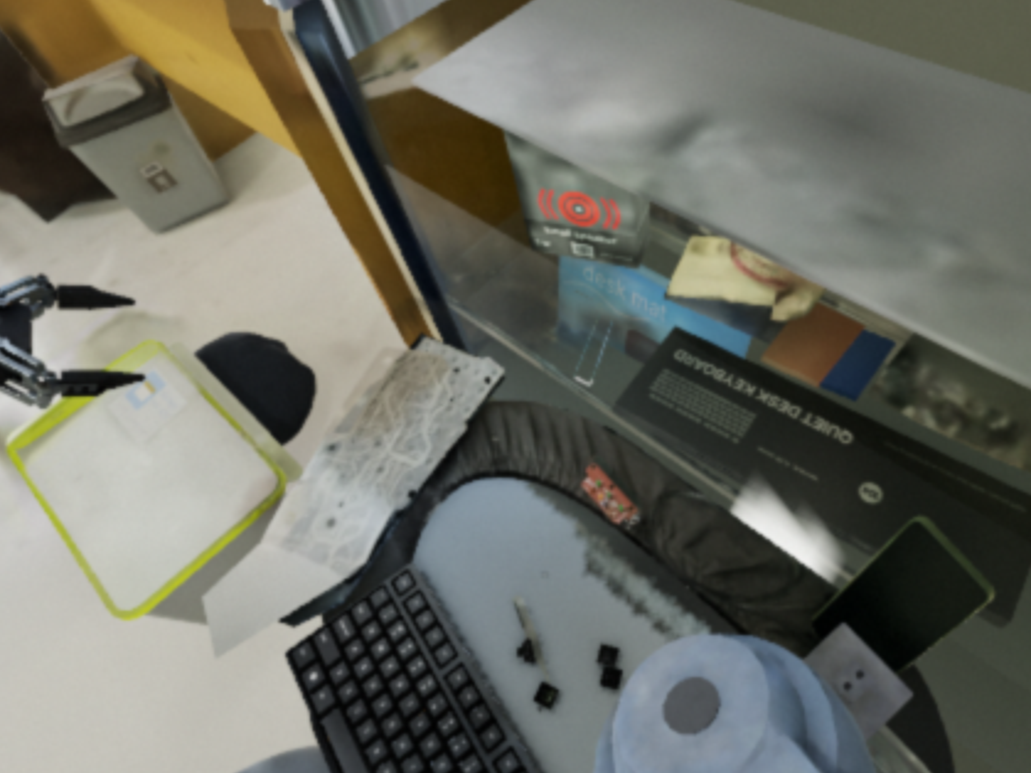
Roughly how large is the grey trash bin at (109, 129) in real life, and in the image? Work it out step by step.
Real span ≈ 38.3 cm
Edge pixels: (89, 74), (177, 226)
Apparent span = √((177 − 89)² + (226 − 74)²) = 176 px
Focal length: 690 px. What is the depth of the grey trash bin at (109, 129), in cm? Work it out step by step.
Depth = focal length × real span / apparent span = 690 × 38.3 / 176 = 150.2 cm
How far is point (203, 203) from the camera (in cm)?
168.8
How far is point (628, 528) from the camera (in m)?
0.68
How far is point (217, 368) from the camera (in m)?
1.26
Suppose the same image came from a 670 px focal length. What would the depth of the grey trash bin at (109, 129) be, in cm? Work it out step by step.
Depth = focal length × real span / apparent span = 670 × 38.3 / 176 = 145.8 cm
